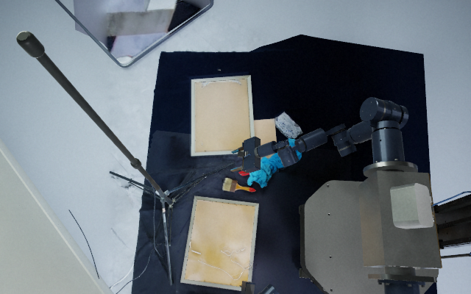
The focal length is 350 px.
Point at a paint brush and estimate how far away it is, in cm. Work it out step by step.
Location: (227, 187)
Edges: (223, 183), (255, 191)
Size in pixels = √((255 - 223)² + (191 - 183)²) = 33 px
Physical size ≈ 20.1 cm
Depth = focal length · physical size / size in pixels = 350 · 20.1 / 33 = 213.2 cm
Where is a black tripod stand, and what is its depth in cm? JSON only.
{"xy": [26, 42], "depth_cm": 63.1}
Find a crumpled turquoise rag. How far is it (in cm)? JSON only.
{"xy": [265, 174], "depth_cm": 210.8}
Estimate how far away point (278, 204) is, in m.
2.079
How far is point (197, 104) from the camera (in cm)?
232.0
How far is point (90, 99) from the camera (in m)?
2.376
